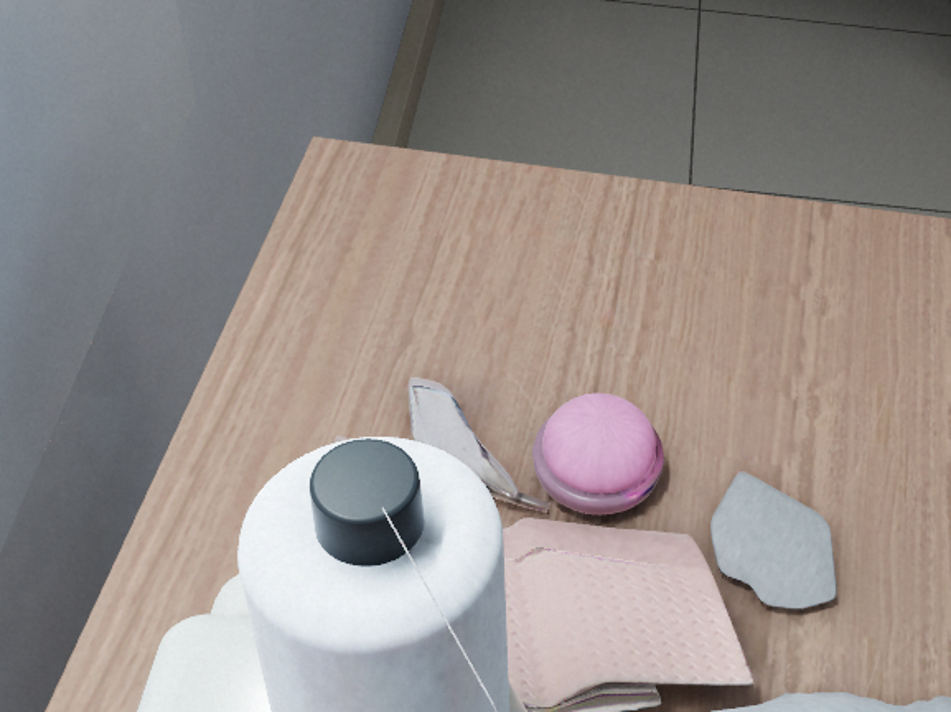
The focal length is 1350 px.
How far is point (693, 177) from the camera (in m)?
2.003
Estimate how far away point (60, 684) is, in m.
0.617
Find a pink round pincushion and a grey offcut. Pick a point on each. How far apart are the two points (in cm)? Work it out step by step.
Pink round pincushion: at (613, 472), depth ≈ 67.4 cm
Grey offcut: at (763, 559), depth ≈ 67.4 cm
Offset across the image ≈ 8.7 cm
Depth offset = 67.4 − 67.4 = 0.0 cm
Total distance = √(offset across the image² + depth offset²) = √(8.7² + 0.0²) = 8.7 cm
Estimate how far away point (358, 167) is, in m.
0.855
